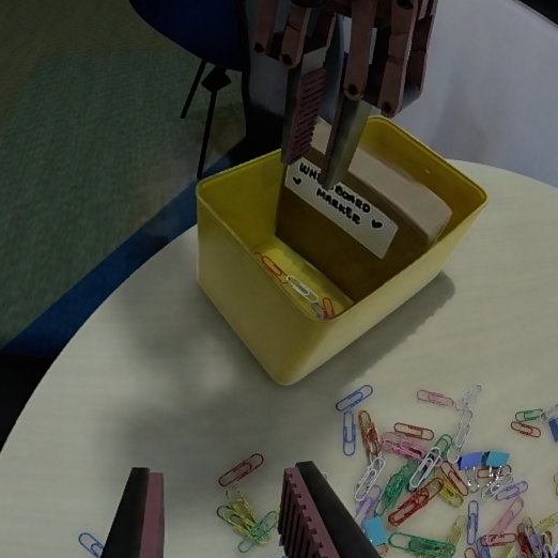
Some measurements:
Query: Depth to point (382, 0), please.
Result: 5.9in
Query: How far from the camera would you say the yellow plastic box near (287, 335) is?
Result: 10.3in
Query: For point (321, 336) and point (370, 102), whose distance to the camera is larger?
Result: Point (321, 336)
Query: how far is point (382, 0) from the yellow plastic box near (287, 335) in real life
Result: 7.4in
Query: Seen from the camera, which is farther off, point (221, 74) or point (220, 183)?
Result: Point (221, 74)
Query: How far back from the lens is point (133, 506)?
Result: 2.9in
